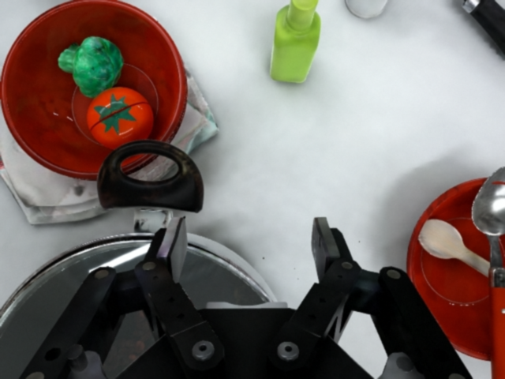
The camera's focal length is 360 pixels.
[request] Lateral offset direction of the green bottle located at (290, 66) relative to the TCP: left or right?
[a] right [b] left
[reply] [a] right
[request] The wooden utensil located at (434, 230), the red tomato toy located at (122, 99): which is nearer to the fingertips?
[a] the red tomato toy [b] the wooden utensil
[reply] [a] the red tomato toy
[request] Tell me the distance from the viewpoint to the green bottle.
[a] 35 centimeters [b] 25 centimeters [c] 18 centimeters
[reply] [a] 35 centimeters
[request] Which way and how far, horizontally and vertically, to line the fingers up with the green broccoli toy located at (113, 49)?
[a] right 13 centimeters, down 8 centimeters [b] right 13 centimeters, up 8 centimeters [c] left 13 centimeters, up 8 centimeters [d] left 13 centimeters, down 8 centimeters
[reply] [c] left 13 centimeters, up 8 centimeters
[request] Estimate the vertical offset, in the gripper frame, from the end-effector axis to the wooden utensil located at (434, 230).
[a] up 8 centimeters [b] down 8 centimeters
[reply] [b] down 8 centimeters
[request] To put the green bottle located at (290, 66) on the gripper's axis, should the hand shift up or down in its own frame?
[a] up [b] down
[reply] [a] up
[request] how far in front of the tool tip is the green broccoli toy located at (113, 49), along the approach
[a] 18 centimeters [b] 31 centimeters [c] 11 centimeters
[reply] [a] 18 centimeters
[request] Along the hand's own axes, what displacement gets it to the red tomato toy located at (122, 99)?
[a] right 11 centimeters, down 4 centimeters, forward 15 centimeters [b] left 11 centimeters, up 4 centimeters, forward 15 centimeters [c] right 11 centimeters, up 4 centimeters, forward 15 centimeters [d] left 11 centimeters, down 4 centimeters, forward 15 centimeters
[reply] [b] left 11 centimeters, up 4 centimeters, forward 15 centimeters
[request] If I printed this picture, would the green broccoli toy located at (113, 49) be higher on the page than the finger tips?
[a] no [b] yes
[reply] [b] yes
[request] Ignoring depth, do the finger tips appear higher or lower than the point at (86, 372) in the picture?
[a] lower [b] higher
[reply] [b] higher
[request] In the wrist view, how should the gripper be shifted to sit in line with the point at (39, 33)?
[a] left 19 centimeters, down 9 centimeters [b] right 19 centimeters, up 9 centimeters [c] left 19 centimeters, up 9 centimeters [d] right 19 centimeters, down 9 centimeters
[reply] [c] left 19 centimeters, up 9 centimeters
